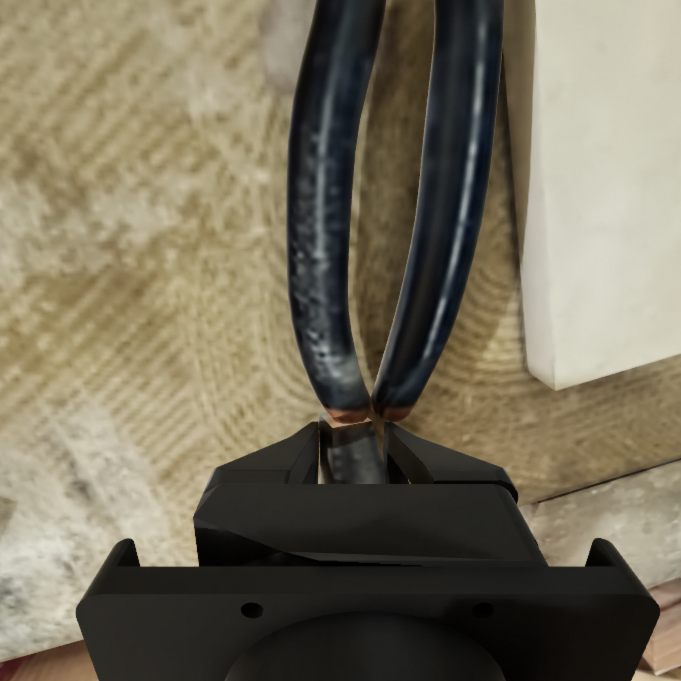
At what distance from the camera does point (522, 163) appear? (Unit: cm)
approx. 16.5 cm
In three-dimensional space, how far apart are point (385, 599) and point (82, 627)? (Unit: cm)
approx. 5.4 cm
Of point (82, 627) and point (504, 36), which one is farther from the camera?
point (504, 36)
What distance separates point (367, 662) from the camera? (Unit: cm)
approx. 6.3 cm
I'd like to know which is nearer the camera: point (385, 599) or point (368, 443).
point (385, 599)
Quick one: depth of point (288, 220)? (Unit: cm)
approx. 13.5 cm
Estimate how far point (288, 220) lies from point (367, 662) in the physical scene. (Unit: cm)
approx. 11.4 cm
